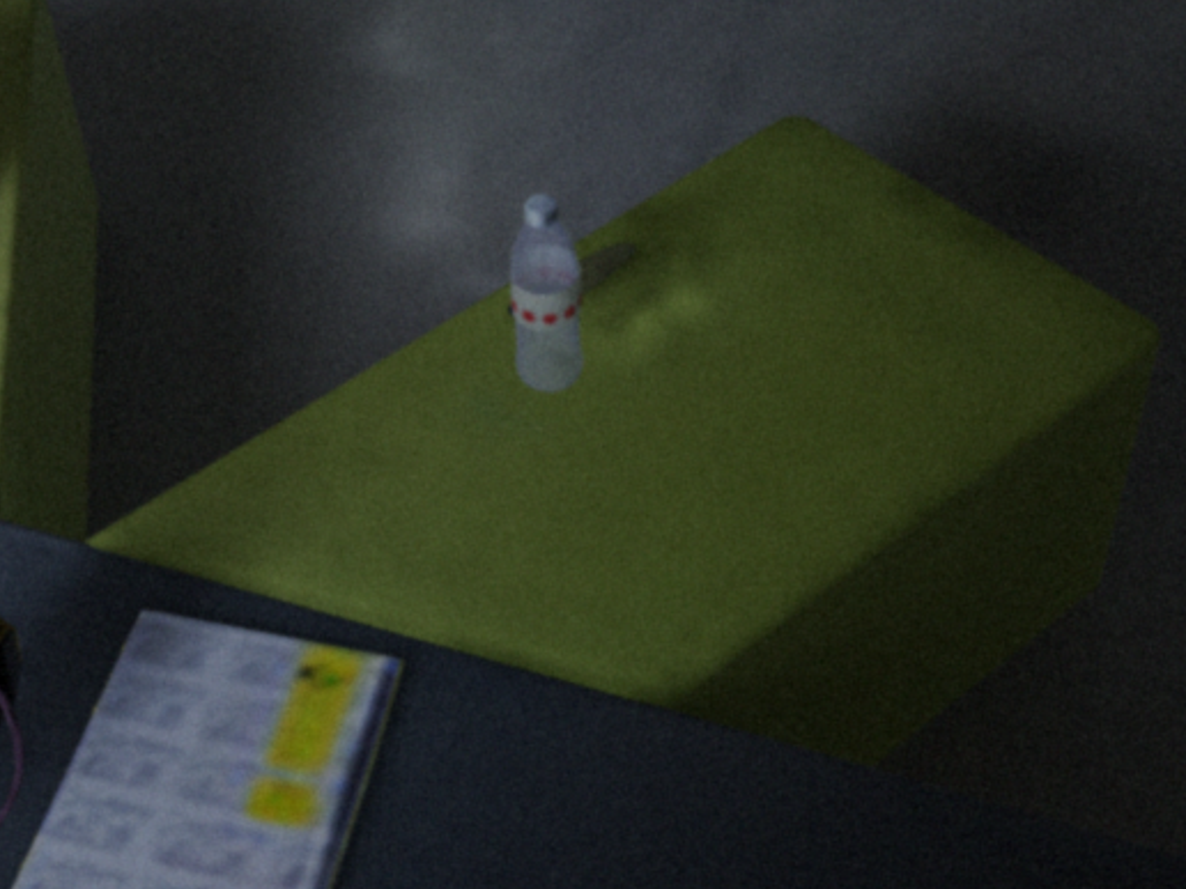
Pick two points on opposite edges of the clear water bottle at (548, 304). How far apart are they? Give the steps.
Real span ≈ 6.4 cm
Endpoints: (512, 306), (581, 304)
Span in the image = sqrt((581 - 512)^2 + (306 - 304)^2) = 69 px
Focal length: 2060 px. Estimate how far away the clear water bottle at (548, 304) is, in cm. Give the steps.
Distance from the camera = focal length * real span / span in the image = 2060 * 6.4 / 69 = 191.1 cm
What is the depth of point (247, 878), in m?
1.623
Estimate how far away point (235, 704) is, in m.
1.741
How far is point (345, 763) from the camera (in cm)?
169.1
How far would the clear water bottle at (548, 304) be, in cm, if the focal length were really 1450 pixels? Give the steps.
Distance from the camera = focal length * real span / span in the image = 1450 * 6.4 / 69 = 134.5 cm
